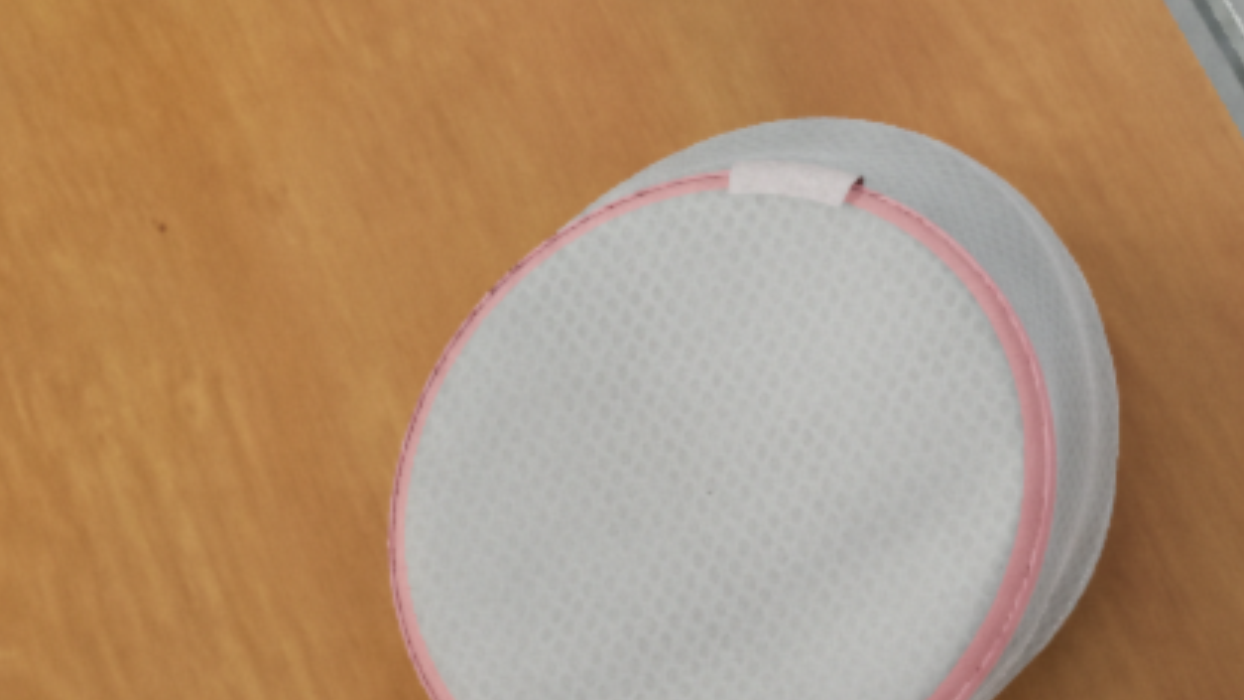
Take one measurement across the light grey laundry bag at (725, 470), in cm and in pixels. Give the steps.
Actual size ≈ 17.9 cm
Endpoints: (395, 470), (1115, 470)
Size in the image = 1115 − 395 = 720 px
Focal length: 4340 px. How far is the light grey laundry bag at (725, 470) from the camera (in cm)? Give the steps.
Depth = focal length × actual size ÷ size in the image = 4340 × 17.9 ÷ 720 = 107.9 cm
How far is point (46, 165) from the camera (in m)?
1.186
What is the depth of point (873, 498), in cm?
101.0
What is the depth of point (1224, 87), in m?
1.237
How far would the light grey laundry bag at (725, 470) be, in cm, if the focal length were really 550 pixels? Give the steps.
Depth = focal length × actual size ÷ size in the image = 550 × 17.9 ÷ 720 = 13.7 cm
